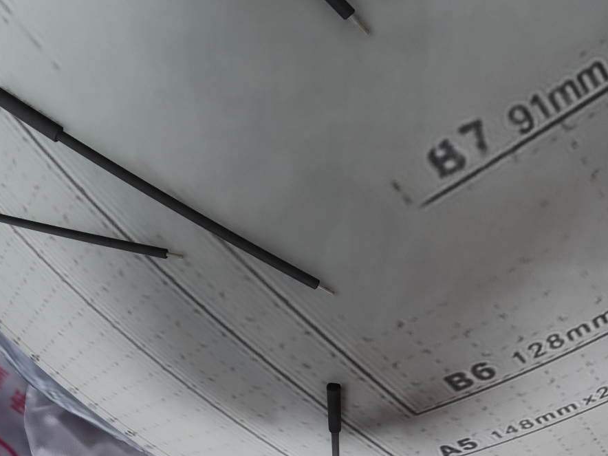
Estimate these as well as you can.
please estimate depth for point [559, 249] roughly 3.1 in
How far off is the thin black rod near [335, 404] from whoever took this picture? roughly 4.5 in
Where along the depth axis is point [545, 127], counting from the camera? roughly 2.6 in
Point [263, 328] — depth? roughly 4.2 in
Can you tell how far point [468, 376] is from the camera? roughly 4.0 in
